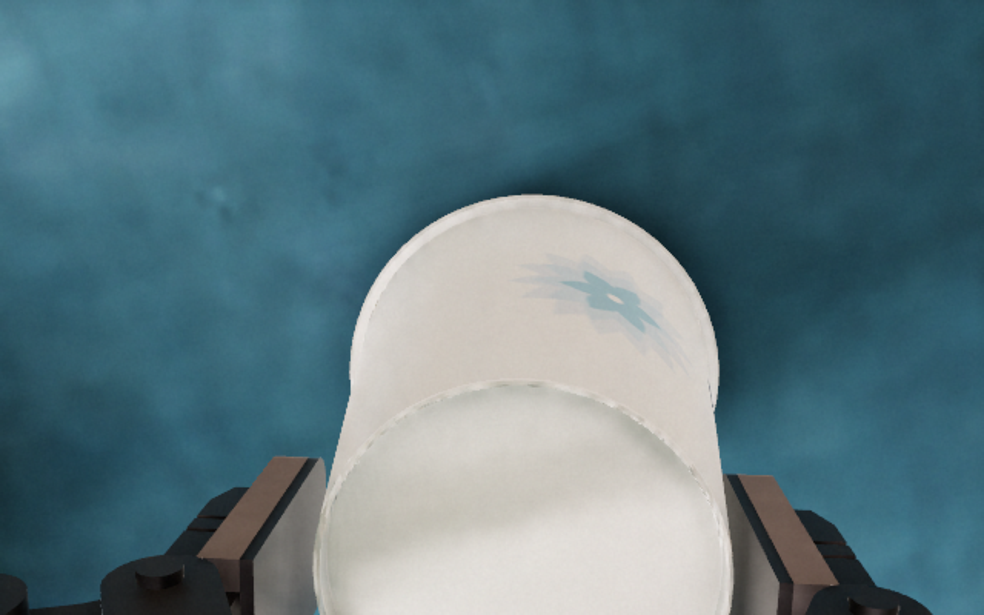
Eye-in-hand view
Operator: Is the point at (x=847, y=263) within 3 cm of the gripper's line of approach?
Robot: nope
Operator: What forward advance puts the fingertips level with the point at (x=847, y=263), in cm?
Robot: 6.5
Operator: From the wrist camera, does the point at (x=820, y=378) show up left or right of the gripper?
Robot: right
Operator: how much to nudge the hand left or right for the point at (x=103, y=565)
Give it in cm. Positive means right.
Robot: -9.3
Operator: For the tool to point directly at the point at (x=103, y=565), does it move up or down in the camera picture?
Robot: down
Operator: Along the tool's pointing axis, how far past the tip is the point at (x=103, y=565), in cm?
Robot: 6.8
